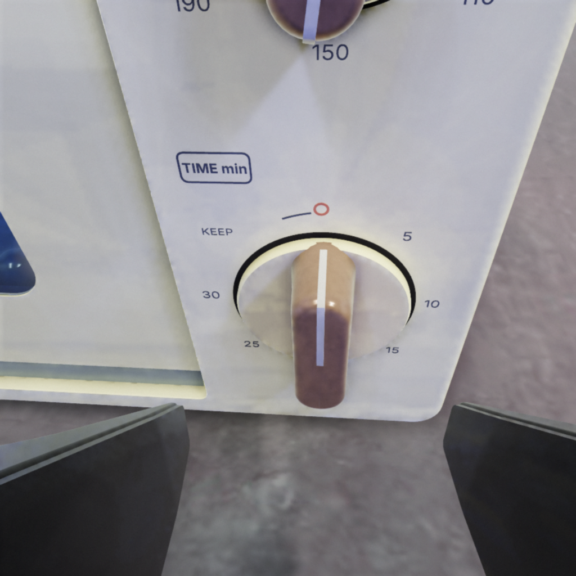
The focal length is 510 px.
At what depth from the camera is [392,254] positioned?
97 millimetres

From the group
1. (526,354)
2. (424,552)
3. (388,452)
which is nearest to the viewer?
(424,552)

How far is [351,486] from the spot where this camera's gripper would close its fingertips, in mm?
73

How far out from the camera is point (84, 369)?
0.144 meters

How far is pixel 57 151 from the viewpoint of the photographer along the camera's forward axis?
0.302 feet

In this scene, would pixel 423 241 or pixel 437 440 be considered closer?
pixel 423 241

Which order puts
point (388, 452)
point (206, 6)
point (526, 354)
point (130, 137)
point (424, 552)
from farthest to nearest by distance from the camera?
1. point (526, 354)
2. point (388, 452)
3. point (424, 552)
4. point (130, 137)
5. point (206, 6)

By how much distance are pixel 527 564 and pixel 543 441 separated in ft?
0.059

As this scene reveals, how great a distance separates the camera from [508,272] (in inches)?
8.61

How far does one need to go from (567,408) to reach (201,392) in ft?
0.406

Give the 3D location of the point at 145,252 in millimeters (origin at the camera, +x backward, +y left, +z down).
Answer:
(-109, 30, -8)

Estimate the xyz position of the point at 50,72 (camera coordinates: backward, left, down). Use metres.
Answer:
(-0.081, 0.038, -0.034)

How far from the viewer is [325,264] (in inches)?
3.52

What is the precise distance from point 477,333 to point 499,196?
0.399 feet

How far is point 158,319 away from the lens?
125 mm

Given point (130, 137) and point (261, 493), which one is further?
point (261, 493)

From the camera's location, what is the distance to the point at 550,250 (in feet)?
0.745

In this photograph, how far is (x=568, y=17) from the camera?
6.5 centimetres

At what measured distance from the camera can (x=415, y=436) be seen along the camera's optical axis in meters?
0.168

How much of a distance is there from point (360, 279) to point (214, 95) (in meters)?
0.043

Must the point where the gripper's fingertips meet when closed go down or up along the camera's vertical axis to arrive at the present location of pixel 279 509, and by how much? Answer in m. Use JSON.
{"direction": "down", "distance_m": 0.042}

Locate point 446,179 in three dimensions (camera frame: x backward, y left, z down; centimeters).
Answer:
(-8.4, -2.6, -1.8)

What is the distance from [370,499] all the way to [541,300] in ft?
0.365

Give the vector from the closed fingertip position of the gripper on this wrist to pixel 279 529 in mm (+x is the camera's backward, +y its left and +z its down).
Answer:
(-54, 8, 46)

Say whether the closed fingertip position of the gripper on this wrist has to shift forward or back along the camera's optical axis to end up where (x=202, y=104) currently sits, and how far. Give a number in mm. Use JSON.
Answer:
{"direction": "back", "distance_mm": 17}

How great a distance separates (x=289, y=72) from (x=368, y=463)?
0.127 metres

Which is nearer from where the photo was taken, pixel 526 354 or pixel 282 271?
pixel 282 271
